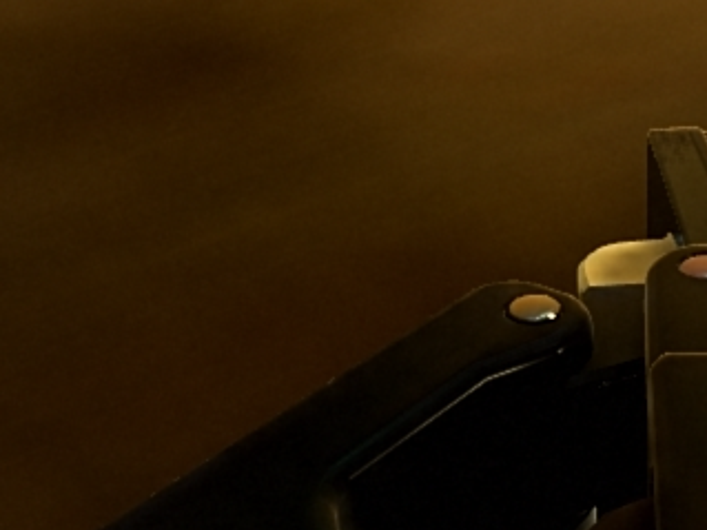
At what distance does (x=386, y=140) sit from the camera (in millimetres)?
219

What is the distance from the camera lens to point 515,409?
0.393 ft

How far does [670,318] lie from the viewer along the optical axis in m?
0.12

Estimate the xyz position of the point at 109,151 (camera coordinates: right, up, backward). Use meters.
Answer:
(-0.043, 0.020, -0.226)

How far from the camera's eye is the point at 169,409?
0.534ft

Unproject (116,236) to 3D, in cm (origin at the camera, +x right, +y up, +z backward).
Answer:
(-3.7, 0.5, -20.1)

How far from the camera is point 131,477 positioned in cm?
15.2

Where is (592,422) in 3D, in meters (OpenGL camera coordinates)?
(0.023, -0.015, -0.121)

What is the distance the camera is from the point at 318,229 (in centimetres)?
19.6

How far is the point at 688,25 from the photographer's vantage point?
0.25 meters

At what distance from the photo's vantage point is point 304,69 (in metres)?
0.25

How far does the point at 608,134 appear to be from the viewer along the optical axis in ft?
0.70
